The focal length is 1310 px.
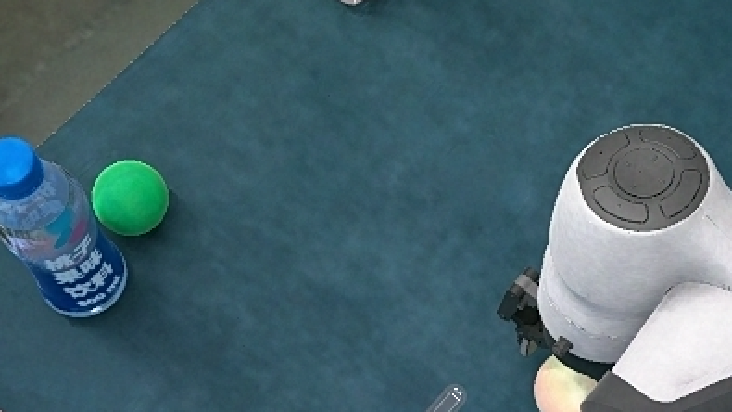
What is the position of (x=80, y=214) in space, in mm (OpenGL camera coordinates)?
(-209, -7, -969)

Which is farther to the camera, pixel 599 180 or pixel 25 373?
pixel 25 373

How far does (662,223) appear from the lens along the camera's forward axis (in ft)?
2.218

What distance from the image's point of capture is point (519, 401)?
103.8cm

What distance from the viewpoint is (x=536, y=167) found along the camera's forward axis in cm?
113.4

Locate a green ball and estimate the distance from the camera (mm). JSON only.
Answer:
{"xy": [136, 188], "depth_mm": 1074}

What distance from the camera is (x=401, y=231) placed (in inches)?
43.77

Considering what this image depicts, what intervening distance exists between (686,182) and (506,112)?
1.589ft

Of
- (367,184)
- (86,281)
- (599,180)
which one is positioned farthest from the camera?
(367,184)

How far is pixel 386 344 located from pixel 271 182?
180mm

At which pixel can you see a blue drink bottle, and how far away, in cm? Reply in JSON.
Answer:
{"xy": [45, 242], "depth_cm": 95.7}

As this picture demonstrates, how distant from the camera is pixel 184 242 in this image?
1115 mm

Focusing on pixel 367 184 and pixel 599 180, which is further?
pixel 367 184

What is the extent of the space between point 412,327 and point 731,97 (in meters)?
0.360

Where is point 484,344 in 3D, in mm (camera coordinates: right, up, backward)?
(97, -113, -1062)

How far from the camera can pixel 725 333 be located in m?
0.680

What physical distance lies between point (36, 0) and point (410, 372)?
131.9 cm

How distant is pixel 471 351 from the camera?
3.476 feet

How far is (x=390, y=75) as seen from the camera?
118.3cm
